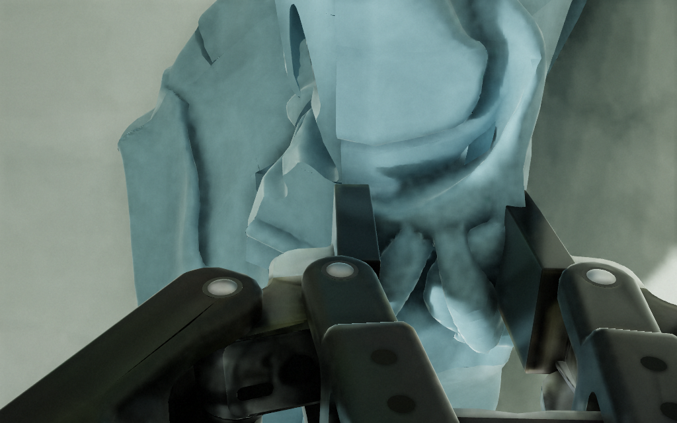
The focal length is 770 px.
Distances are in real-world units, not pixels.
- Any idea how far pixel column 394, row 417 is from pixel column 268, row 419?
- 153 millimeters
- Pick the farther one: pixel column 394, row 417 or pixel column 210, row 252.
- pixel column 210, row 252
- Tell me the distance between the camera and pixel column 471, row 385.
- 207 millimeters
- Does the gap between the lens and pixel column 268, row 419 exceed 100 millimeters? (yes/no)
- yes
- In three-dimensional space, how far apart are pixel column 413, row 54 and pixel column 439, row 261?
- 43 millimeters
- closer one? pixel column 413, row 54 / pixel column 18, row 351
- pixel column 413, row 54
